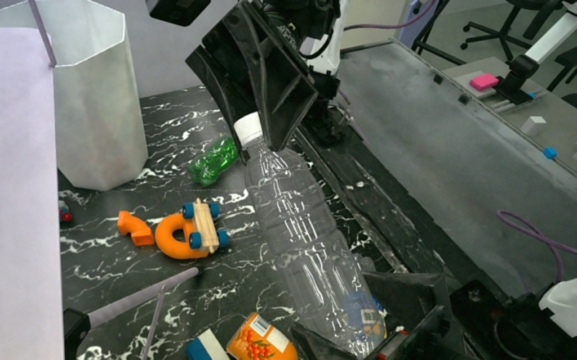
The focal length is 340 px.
1. Distance of the green plastic bottle at (213, 161) relative to the clear plastic bottle at (278, 199), in centimetres? No need to be exact.
46
2. Where along the depth axis is the pink block at (481, 83), counting from the camera, in centimetres? No need to be exact.
104
3. So how far away from us is the green plastic bottle at (213, 161) in this picture, in centimetres? No need to be exact.
69
4. Please report the distance between the lens and the point at (421, 118). I need it in centimetres. No need to be exact.
94
5. Need depth of the colourful toy at (207, 239) from the camera. I need it in centimetres. No need to be exact.
59
